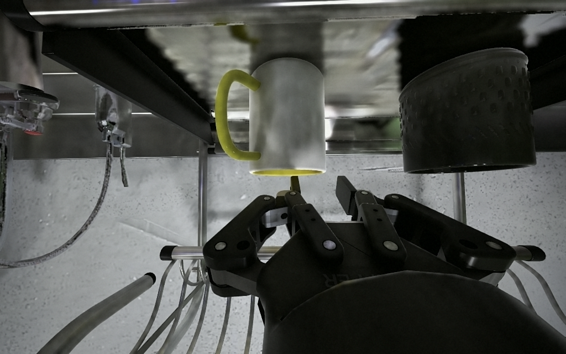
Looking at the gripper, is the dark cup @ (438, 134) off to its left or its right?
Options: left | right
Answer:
right
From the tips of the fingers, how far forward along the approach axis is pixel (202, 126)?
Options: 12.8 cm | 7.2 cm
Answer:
12.8 cm
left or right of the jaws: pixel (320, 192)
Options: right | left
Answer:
right
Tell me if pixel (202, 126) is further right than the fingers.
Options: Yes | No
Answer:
No
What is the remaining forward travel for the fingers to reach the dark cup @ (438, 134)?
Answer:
1.3 cm
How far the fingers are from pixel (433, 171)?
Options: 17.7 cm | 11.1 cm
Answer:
17.7 cm
